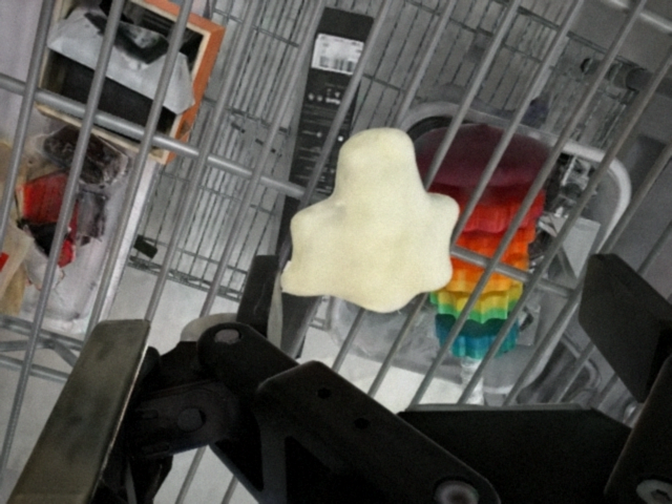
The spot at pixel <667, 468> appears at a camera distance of 78 mm.
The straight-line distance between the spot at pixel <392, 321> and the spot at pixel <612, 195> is 323 mm.
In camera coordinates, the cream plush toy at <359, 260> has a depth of 194 mm.
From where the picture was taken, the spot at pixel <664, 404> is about 90 mm away.
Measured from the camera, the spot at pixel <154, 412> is 110 mm away.
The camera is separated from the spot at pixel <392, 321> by 807 mm.
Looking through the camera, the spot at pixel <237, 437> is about 120 mm away.
